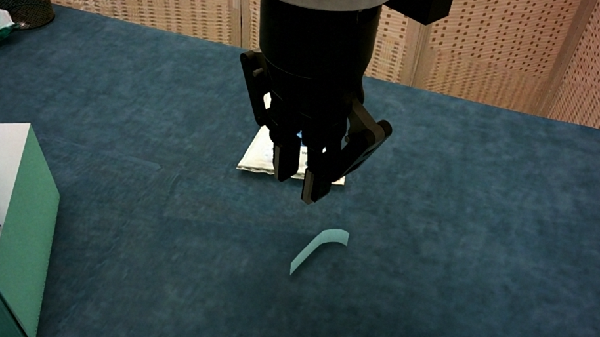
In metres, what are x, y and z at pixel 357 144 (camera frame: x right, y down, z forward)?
(0.037, -0.015, 0.326)

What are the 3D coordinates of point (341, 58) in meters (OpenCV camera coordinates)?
(0.025, -0.065, 0.304)

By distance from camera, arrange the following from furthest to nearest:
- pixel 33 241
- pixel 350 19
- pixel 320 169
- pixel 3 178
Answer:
pixel 33 241, pixel 3 178, pixel 320 169, pixel 350 19

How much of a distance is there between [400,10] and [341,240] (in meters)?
0.236

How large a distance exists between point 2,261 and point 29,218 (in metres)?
0.068

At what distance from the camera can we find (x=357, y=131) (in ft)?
1.099

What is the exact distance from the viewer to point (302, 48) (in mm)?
298

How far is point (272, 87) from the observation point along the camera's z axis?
360mm

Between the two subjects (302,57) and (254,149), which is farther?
(254,149)

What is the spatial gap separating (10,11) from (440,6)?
64.3 centimetres

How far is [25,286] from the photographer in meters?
0.394

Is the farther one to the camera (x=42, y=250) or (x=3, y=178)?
(x=42, y=250)

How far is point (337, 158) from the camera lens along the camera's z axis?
0.350 meters

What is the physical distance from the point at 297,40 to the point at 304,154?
270 mm

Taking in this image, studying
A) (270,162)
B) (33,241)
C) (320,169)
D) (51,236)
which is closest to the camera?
(320,169)

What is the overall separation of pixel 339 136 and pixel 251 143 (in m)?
0.224

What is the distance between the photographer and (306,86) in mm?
345

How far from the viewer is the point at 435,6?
32.6cm

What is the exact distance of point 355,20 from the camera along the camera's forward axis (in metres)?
0.291

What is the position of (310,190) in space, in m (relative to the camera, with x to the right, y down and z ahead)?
(0.009, 0.017, 0.399)

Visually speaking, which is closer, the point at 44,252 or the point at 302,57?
the point at 302,57

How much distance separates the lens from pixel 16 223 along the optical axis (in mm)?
390

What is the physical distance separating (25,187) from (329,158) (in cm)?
25.3
